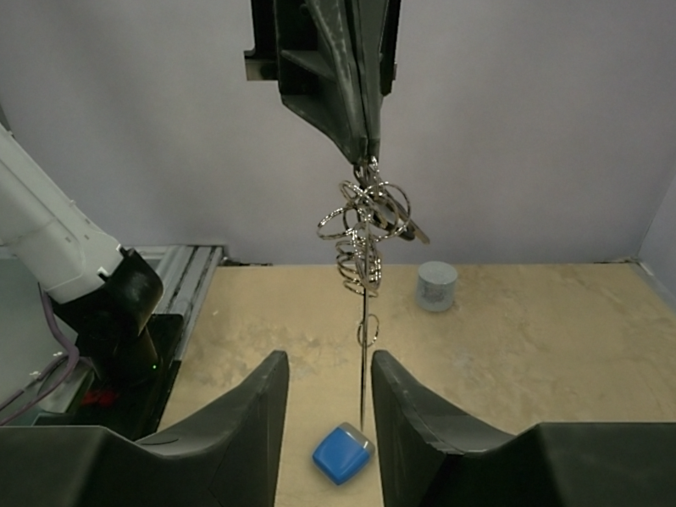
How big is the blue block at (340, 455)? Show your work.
True span ~ 5.4 cm
Edges: (323, 473), (363, 434)
Span in the image = sqrt((363 - 323)**2 + (473 - 434)**2) = 56 px
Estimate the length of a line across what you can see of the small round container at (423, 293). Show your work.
True span ~ 5.5 cm
Edges: (415, 293), (453, 298)
Span in the image = sqrt((453 - 415)**2 + (298 - 293)**2) = 38 px
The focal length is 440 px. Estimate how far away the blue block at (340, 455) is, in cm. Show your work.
Distance from the camera = focal length * true span / span in the image = 440 * 5.4 / 56 = 42.4 cm
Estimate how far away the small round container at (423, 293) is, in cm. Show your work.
Distance from the camera = focal length * true span / span in the image = 440 * 5.5 / 38 = 63.7 cm
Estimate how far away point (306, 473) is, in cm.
43.9
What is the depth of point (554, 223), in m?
0.759
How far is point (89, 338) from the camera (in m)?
0.422
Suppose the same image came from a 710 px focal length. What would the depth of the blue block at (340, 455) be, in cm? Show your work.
Distance from the camera = focal length * true span / span in the image = 710 * 5.4 / 56 = 68.5 cm
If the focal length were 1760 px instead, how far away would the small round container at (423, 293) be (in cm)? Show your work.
Distance from the camera = focal length * true span / span in the image = 1760 * 5.5 / 38 = 254.7 cm
